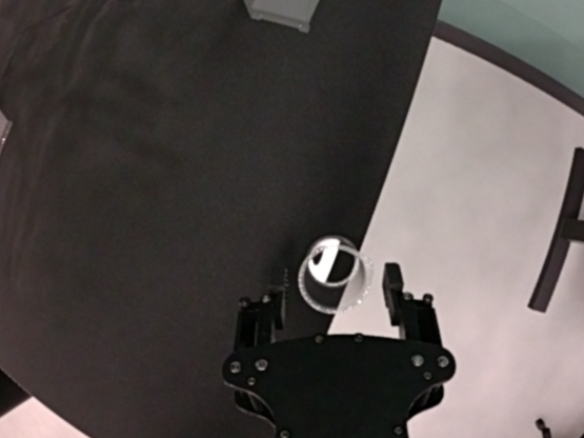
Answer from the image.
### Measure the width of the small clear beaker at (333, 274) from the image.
roughly 0.038 m

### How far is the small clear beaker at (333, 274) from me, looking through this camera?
roughly 0.219 m

